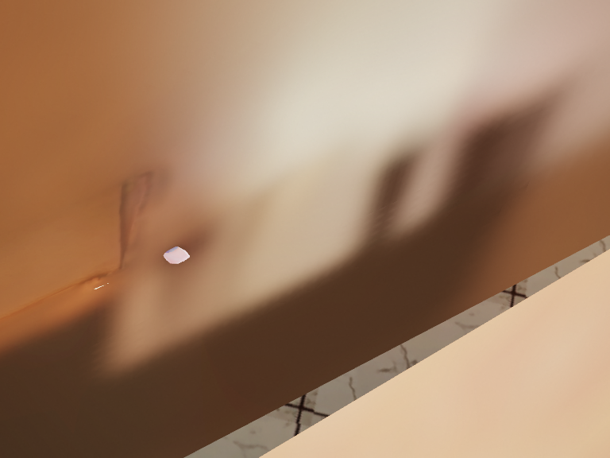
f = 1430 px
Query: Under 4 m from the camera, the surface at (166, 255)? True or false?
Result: True
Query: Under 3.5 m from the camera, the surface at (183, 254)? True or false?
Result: True
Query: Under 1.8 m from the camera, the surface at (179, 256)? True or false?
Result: False
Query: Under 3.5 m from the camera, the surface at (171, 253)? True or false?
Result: True
